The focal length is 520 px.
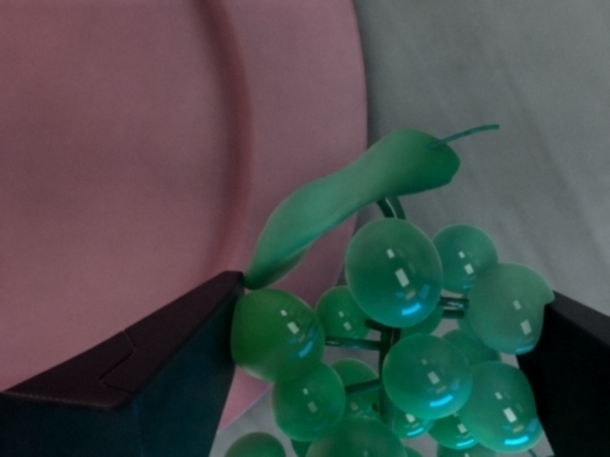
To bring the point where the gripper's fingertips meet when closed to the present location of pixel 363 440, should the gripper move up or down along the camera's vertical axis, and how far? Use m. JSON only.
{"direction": "down", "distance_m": 0.019}

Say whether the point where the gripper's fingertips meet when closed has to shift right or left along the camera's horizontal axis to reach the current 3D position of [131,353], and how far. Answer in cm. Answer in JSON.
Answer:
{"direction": "left", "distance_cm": 3.7}

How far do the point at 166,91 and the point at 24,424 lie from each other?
0.383ft

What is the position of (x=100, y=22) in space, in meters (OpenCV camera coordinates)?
(-0.054, -0.055, 0.139)

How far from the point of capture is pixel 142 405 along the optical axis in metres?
0.062

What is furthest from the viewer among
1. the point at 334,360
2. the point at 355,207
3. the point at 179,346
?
the point at 334,360

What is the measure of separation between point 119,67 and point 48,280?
0.231ft

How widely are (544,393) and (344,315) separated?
0.039m

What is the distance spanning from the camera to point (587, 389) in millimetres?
81

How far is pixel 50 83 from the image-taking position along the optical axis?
14.4cm

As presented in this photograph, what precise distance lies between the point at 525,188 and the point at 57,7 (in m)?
0.140

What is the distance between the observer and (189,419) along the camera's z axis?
7.9 centimetres

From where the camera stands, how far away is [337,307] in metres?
0.106

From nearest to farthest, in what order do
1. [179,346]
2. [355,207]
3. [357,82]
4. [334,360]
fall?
[179,346]
[355,207]
[357,82]
[334,360]

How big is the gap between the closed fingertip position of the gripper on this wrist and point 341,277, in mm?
55

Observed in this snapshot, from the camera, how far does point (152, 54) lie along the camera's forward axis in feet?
0.464

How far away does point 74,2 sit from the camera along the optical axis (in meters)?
0.138

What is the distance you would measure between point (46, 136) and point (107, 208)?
0.085 feet

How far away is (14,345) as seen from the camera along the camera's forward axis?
172 millimetres

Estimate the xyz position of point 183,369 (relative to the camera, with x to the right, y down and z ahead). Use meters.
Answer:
(-0.017, 0.020, 0.075)

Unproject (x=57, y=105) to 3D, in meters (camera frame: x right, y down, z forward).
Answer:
(-0.069, -0.034, 0.146)

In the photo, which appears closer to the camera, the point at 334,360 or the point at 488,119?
the point at 488,119

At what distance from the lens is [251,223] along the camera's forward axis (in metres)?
0.148

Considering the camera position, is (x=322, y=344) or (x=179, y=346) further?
(x=322, y=344)

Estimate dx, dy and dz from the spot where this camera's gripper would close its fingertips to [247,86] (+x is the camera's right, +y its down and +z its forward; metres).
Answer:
(-0.029, -0.052, 0.025)

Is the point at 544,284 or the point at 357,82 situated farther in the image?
the point at 357,82
